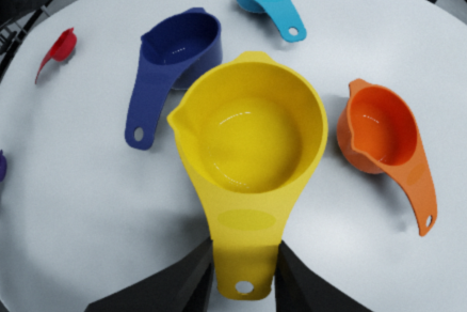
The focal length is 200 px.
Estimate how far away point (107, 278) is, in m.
0.14
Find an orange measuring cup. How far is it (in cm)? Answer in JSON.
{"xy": [398, 144], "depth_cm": 15.2}
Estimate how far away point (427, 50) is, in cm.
20.3
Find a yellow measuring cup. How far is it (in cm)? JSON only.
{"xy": [238, 106], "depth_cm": 16.0}
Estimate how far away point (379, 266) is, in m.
0.14
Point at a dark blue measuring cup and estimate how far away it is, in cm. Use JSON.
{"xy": [161, 56], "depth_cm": 18.4}
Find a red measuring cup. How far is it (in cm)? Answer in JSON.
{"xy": [66, 44], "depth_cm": 19.6}
